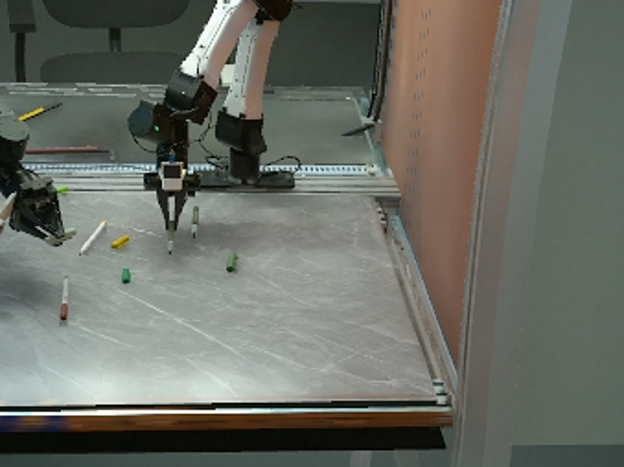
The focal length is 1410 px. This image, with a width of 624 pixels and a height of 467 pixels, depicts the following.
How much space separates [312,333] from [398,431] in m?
0.222

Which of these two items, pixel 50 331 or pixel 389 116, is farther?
pixel 389 116

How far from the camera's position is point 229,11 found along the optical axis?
2592mm

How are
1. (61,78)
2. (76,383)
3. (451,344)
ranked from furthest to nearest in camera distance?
1. (61,78)
2. (451,344)
3. (76,383)

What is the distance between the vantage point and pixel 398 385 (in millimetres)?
2192

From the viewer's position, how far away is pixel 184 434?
7.117ft

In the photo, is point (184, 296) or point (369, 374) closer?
point (369, 374)

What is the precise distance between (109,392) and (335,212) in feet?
2.478

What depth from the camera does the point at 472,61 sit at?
2.153 metres

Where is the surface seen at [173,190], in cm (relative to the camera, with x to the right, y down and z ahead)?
(-25.1, -7.9, 256.1)

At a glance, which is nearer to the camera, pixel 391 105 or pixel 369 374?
pixel 369 374

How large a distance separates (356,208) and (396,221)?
0.102 m

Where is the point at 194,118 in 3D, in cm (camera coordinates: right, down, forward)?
(-21.5, -21.0, 256.7)

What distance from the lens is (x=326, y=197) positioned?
2.791 m

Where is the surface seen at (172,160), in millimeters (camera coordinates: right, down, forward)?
(-247, -128, 2479)

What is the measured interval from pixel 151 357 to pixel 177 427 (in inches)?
5.74

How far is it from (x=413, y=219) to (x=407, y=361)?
495 mm

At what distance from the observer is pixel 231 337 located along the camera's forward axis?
2283 millimetres

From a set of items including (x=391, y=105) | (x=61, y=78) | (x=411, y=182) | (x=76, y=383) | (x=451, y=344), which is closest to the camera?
(x=76, y=383)

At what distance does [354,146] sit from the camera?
3007mm

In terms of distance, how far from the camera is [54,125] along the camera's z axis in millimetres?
3008

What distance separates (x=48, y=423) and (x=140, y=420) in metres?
0.137

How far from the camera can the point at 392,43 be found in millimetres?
2936
